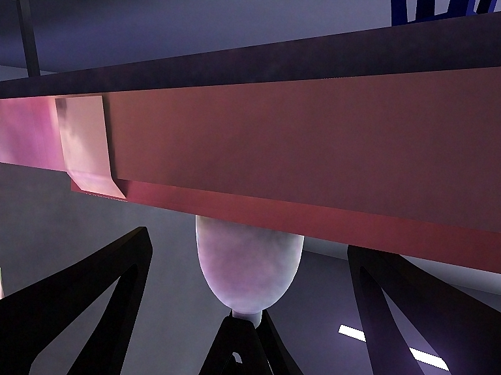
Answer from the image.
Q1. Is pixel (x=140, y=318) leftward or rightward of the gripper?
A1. Left

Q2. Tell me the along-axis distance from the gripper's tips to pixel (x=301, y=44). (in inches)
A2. 11.6 in

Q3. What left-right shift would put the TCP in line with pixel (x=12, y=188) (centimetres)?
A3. 15.7 cm to the left

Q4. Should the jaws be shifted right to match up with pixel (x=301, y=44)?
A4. Yes

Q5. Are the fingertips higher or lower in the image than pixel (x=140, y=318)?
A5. Higher

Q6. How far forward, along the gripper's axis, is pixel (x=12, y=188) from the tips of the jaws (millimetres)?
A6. 65 mm

